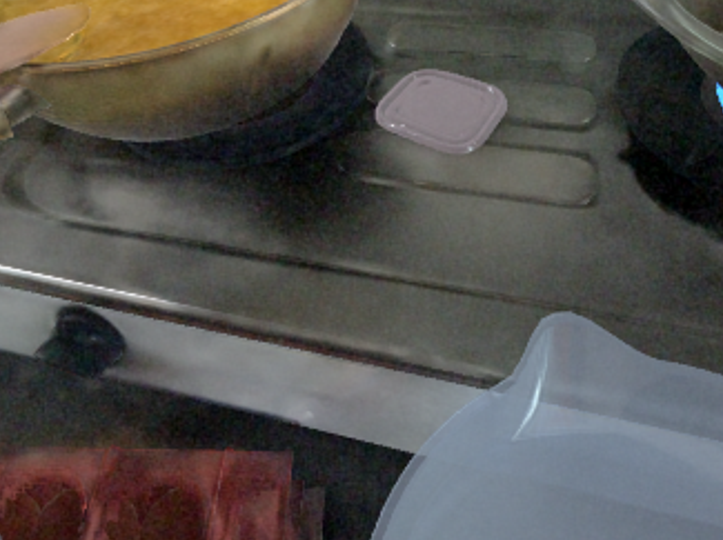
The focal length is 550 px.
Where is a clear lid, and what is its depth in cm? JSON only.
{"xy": [448, 114], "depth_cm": 39.0}
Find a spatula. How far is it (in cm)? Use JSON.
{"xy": [5, 56], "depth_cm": 26.3}
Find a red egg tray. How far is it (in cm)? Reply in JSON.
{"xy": [87, 470], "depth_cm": 22.4}
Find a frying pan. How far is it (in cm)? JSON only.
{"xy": [154, 98], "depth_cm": 29.1}
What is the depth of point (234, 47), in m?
0.28
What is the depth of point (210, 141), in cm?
37.8
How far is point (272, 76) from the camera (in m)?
0.32
